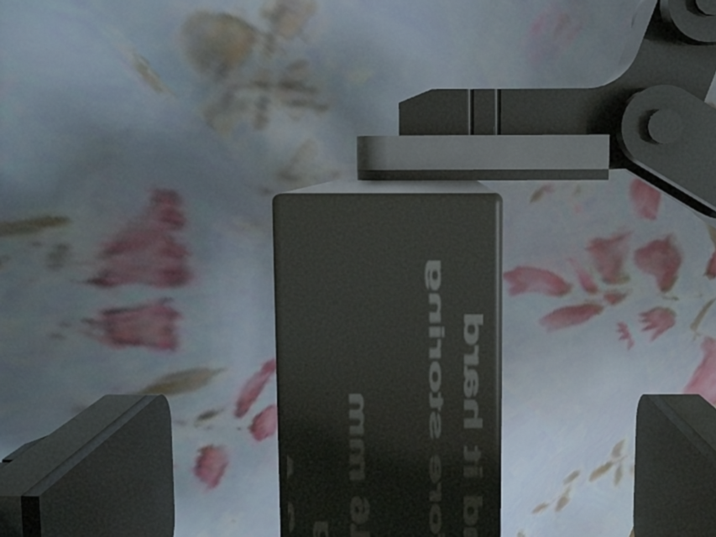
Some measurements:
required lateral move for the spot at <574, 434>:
right
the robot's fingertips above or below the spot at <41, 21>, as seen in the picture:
below
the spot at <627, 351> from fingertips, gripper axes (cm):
right by 7.6, then down by 3.0, then forward by 20.8
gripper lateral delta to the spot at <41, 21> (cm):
left by 9.1
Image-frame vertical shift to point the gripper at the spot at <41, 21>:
up
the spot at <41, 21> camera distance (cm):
21.6
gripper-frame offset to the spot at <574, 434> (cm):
right by 5.6, then down by 5.9, then forward by 20.2
